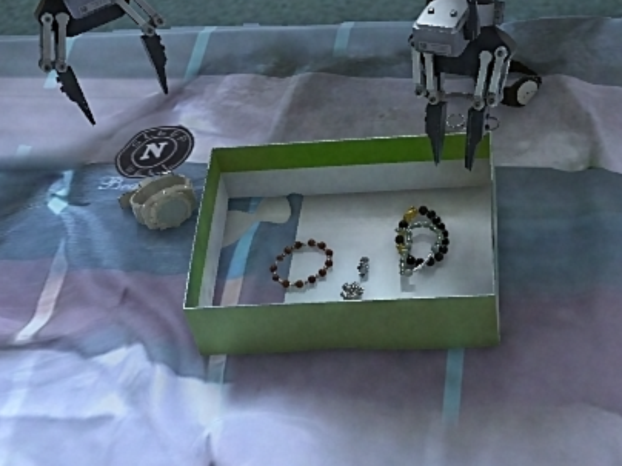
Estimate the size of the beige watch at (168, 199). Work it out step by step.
Actual span ≈ 6.2 cm
Edge pixels: (134, 210), (194, 192)
Span in the image = √((194 − 134)² + (210 − 192)²) = 63 px
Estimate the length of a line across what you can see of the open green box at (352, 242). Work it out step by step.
Actual span ≈ 28.5 cm
Edge pixels: (192, 247), (496, 239)
Span in the image = √((496 − 192)² + (247 − 239)²) = 304 px
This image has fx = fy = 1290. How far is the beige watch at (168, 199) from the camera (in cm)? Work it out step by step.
Depth = focal length × actual span / span in the image = 1290 × 6.2 / 63 = 127.0 cm
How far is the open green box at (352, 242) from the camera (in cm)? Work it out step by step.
Depth = focal length × actual span / span in the image = 1290 × 28.5 / 304 = 120.9 cm
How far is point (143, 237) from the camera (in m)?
1.280
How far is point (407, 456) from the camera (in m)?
1.087
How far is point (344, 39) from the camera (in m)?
1.443
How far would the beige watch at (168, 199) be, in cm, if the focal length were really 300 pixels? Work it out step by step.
Depth = focal length × actual span / span in the image = 300 × 6.2 / 63 = 29.5 cm
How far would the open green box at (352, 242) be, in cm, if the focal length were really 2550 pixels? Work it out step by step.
Depth = focal length × actual span / span in the image = 2550 × 28.5 / 304 = 239.1 cm
